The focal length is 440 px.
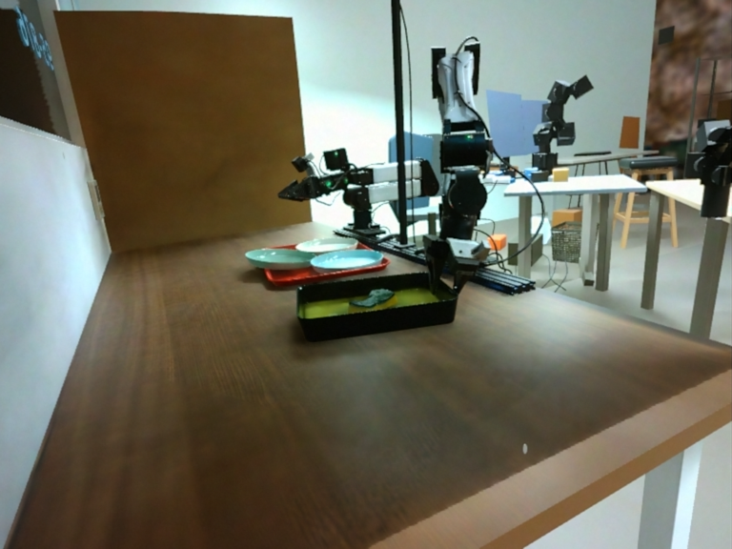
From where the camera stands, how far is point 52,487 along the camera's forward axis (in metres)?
0.427

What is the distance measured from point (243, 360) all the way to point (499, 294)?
1.597 ft

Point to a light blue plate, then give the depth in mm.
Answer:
(341,258), 1211 mm

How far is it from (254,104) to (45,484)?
61.59 inches

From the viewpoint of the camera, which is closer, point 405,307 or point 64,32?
point 405,307

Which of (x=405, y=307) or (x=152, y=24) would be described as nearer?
(x=405, y=307)

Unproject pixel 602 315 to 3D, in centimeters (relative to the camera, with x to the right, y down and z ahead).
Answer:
(38.4, 6.6, 72.2)

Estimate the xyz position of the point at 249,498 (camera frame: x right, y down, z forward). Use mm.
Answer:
(-103, 198, 394)

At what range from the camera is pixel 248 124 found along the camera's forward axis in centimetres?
173.7

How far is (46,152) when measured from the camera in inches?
33.68

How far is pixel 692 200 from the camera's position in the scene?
1777 mm

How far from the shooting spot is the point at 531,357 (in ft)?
1.972

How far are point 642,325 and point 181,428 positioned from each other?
657 millimetres

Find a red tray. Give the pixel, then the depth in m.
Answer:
(288, 274), 1.108 m

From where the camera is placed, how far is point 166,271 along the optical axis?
1266 millimetres

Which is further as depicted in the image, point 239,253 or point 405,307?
point 239,253

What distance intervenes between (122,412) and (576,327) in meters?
0.645

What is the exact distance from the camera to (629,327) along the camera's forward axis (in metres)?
0.669

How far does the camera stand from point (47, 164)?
0.840m
